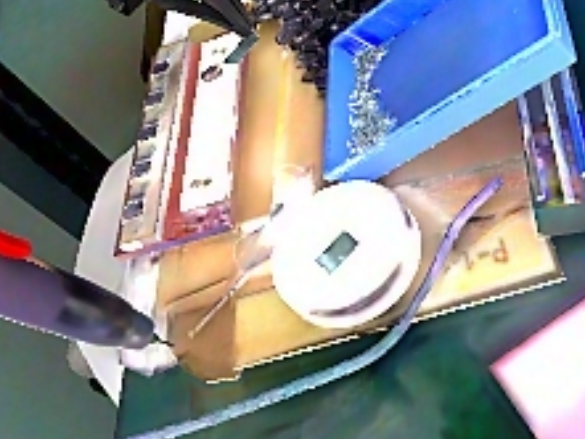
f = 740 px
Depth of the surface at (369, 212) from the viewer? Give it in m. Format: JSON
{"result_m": 0.537}
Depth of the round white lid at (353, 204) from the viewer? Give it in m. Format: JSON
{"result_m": 0.548}
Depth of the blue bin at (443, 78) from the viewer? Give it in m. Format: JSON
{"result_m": 0.560}
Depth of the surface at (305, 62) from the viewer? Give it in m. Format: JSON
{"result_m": 0.680}
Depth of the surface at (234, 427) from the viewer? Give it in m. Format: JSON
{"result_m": 0.532}
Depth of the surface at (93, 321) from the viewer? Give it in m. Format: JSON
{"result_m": 0.478}
